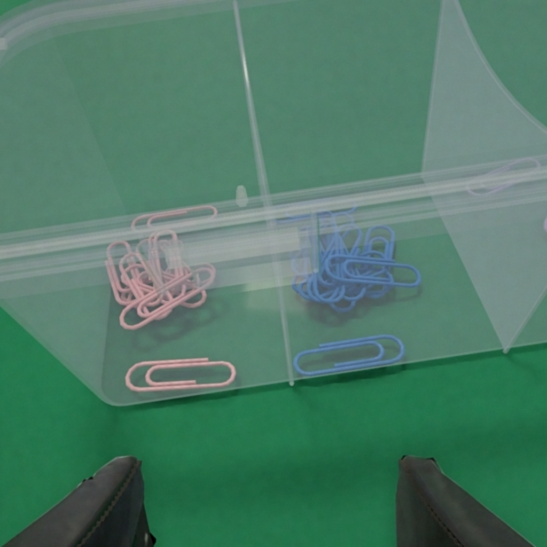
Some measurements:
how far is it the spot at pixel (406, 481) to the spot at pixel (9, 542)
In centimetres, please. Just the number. 4.8
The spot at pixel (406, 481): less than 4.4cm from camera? No.
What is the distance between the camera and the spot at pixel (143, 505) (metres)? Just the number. 0.079
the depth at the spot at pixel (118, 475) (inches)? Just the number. 2.7
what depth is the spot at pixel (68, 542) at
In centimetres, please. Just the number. 5.3
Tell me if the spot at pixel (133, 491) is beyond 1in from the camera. Yes.
